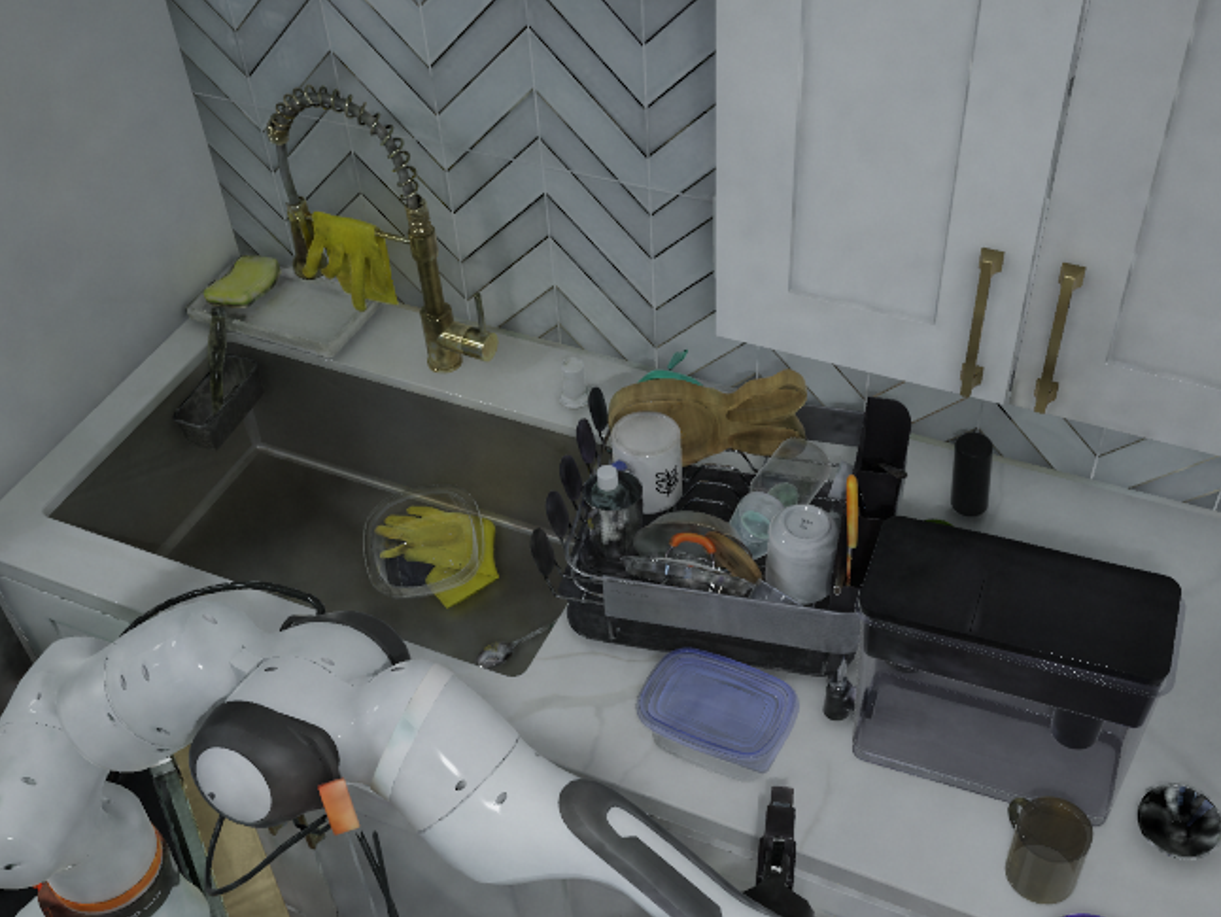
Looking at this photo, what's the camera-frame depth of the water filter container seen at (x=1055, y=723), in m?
1.33 meters
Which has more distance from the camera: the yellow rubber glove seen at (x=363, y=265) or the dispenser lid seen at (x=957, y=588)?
The yellow rubber glove
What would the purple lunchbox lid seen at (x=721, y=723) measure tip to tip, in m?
0.16 meters
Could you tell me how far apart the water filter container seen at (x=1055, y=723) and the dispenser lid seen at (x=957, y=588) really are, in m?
0.16 meters
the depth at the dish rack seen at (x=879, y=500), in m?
1.61 meters
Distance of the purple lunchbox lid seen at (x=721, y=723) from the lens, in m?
1.46 meters
